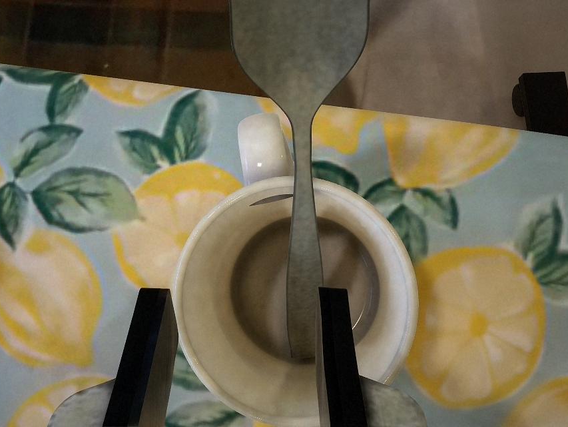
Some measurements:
Query: What's the as-the-crow-flies distance from the metal spoon at [313, 49] to point [366, 375]? Reply in plain English.
Result: The distance is about 114 mm.
Query: How do the metal spoon at [313, 49] and point [366, 375] compare, which is closer to the camera? Reply in plain English.
Result: I'd say the metal spoon at [313, 49].
Query: distance from camera to point [322, 121]? Reply in plain English.
Result: Around 286 mm.
Query: Camera distance of point [423, 325]? Reply in plain English.
Result: Roughly 270 mm.
Query: What's the depth to point [343, 337]? Reply in plain English.
Result: It's about 117 mm away.
Query: How far is point [427, 234] from where the picture was taken? Reply in plain English.
Result: 274 mm from the camera.
Query: Work out how far point [343, 337] is from point [423, 325]. Reply in plain English.
Result: Roughly 165 mm.
